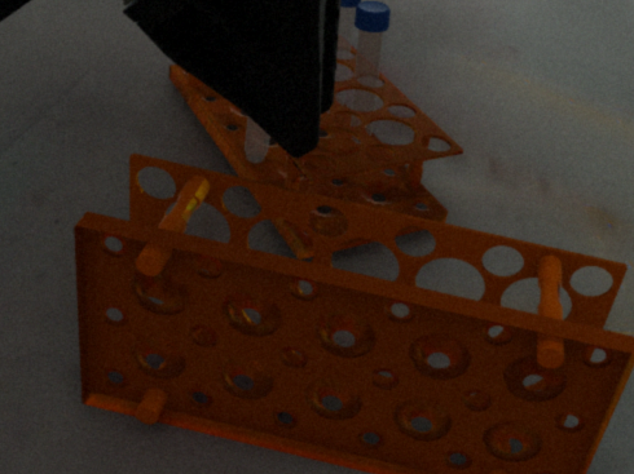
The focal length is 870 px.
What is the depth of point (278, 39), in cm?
30.9
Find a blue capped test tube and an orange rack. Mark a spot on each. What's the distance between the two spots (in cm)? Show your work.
Blue capped test tube: at (369, 65), depth ≈ 54.0 cm
Orange rack: at (437, 322), depth ≈ 33.3 cm
Gap across the image ≈ 12.7 cm
Depth gap = 54.0 - 33.3 = 20.7 cm
Distance = √(gap across the image² + depth gap²) = √(12.7² + 20.7²) = 24.3 cm
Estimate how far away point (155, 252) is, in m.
0.325
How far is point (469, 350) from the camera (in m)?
0.338
